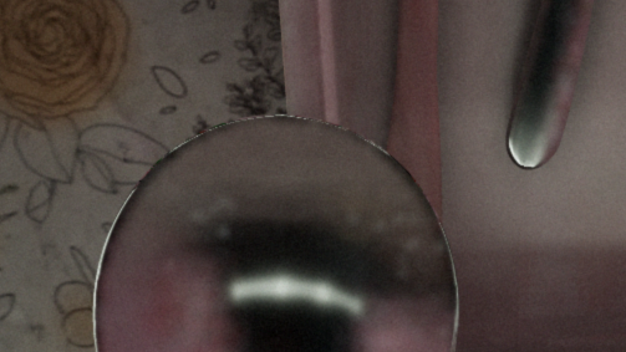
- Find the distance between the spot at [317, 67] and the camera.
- 115 millimeters
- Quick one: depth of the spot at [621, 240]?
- 188 millimeters
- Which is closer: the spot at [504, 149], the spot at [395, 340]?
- the spot at [395, 340]
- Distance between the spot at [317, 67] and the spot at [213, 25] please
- 70 millimeters
